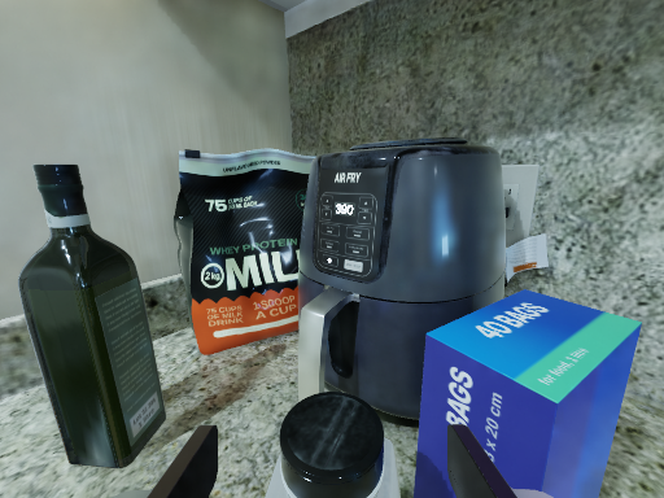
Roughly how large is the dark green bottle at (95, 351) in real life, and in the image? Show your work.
True size ≈ 28.7 cm
Opposite edges: (53, 184), (124, 467)
Size in the image = √((124 − 53)² + (467 − 184)²) = 292 px
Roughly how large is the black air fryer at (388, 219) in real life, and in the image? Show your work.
True size ≈ 23.5 cm
Opposite edges: (303, 214), (505, 227)
Size in the image = √((505 − 303)² + (227 − 214)²) = 202 px
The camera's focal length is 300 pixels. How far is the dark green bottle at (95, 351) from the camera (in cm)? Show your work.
Depth = focal length × true size / size in the image = 300 × 28.7 / 292 = 29.5 cm
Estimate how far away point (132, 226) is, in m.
0.51
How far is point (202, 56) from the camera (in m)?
0.56
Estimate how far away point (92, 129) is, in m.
0.45
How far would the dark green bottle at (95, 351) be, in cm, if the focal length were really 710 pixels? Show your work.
Depth = focal length × true size / size in the image = 710 × 28.7 / 292 = 69.8 cm
